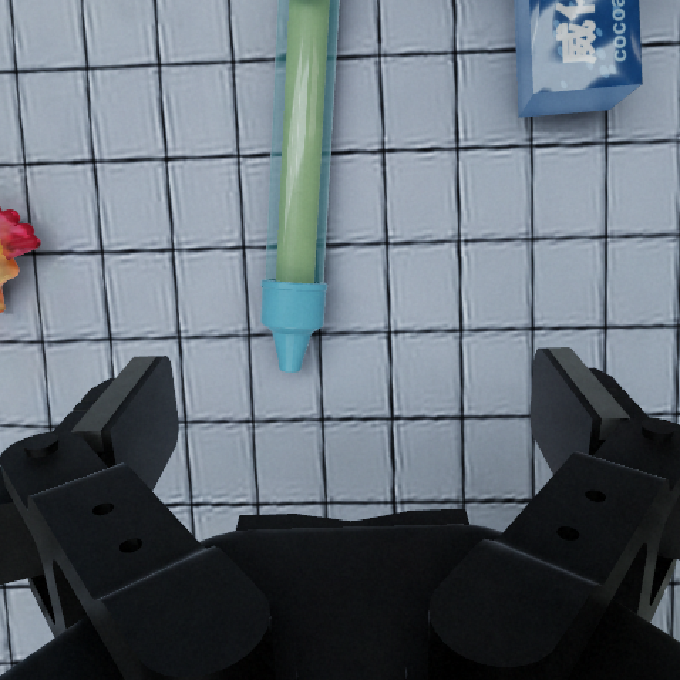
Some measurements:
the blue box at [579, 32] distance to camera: 28.0 cm
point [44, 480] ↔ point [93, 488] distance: 1.6 cm
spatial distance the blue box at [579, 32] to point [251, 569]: 28.4 cm
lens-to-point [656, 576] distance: 10.0 cm
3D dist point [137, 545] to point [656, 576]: 7.7 cm
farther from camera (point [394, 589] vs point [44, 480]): Point [44, 480]
